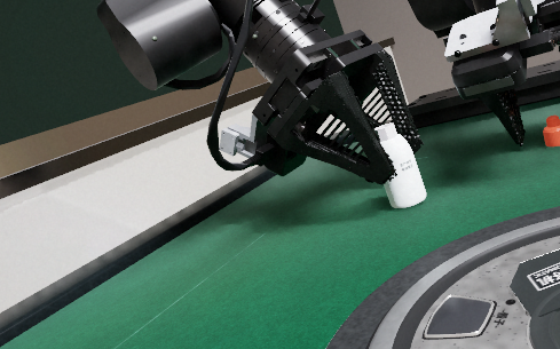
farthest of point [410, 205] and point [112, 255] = point [112, 255]
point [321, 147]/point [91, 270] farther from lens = point [91, 270]
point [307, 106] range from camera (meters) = 0.33
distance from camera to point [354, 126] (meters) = 0.33
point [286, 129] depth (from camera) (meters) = 0.35
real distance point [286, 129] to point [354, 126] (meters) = 0.05
